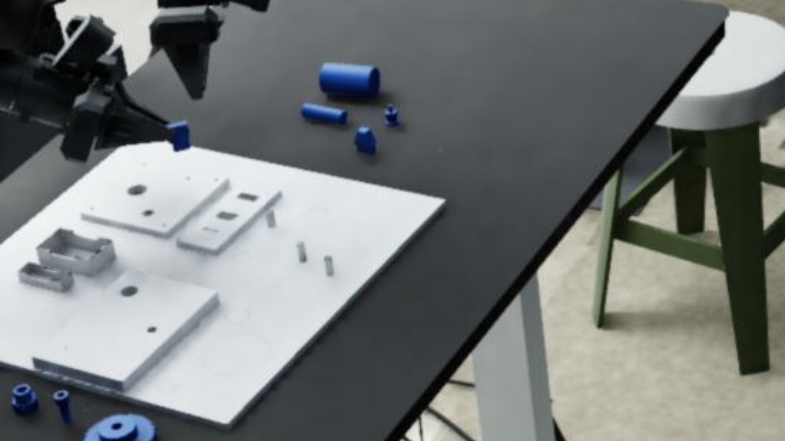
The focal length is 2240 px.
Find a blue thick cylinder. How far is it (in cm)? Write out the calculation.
Pixel: (358, 80)
Edges: (319, 77), (379, 83)
Apparent size = √((379 − 319)² + (83 − 77)²) = 60 px
Actual size ≈ 6.5 cm
Depth = focal length × actual size / apparent size = 2240 × 6.5 / 60 = 242.7 cm
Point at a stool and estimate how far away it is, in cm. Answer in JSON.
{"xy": [767, 73], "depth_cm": 322.1}
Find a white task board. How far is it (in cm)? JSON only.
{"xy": [259, 271], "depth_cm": 213.5}
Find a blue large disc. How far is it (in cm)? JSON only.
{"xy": [111, 435], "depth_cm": 191.1}
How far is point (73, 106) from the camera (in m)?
2.096
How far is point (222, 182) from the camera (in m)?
2.269
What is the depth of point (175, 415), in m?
1.961
